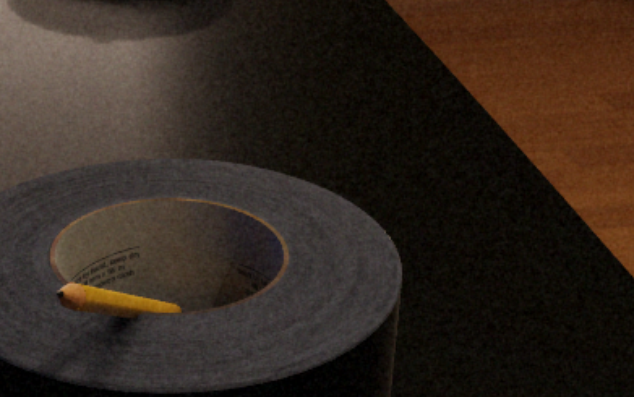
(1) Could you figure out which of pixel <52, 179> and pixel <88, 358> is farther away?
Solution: pixel <52, 179>
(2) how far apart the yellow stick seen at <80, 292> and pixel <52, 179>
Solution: about 17.5 cm
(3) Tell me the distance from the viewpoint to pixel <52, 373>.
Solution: about 52.2 cm
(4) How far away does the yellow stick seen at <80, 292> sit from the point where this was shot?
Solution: about 46.7 cm
